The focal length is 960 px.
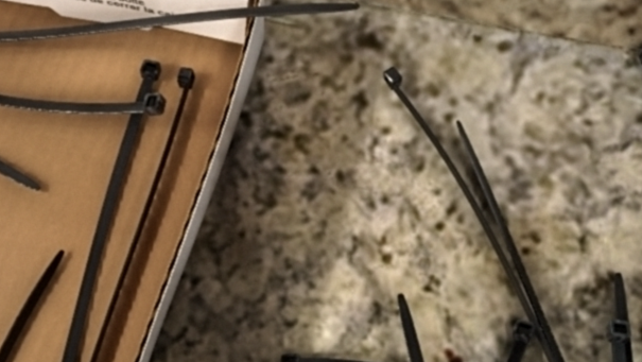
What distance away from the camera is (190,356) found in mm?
345

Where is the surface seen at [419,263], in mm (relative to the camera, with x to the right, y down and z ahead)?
(37, 31, 362)

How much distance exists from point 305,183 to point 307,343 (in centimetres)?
6.4

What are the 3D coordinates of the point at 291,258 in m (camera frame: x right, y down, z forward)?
(-0.011, 0.029, 0.362)

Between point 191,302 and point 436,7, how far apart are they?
15.9cm

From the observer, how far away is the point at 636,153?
1.257 ft

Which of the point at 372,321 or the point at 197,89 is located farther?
the point at 197,89

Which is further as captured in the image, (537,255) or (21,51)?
(21,51)

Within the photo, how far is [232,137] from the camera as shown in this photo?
1.253 ft

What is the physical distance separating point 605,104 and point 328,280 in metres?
0.135

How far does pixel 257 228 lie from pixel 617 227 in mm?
137

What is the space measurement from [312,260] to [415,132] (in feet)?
0.224

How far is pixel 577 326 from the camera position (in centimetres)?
35.3

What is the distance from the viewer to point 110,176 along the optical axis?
0.369 m

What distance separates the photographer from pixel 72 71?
390 mm

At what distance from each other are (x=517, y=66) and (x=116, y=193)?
171 mm

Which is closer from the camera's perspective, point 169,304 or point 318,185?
point 169,304

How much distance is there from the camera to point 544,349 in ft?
1.116

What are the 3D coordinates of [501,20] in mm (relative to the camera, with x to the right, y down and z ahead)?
(75, -67, 402)

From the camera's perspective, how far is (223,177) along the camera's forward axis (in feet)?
1.229

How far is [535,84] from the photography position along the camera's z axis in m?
0.395
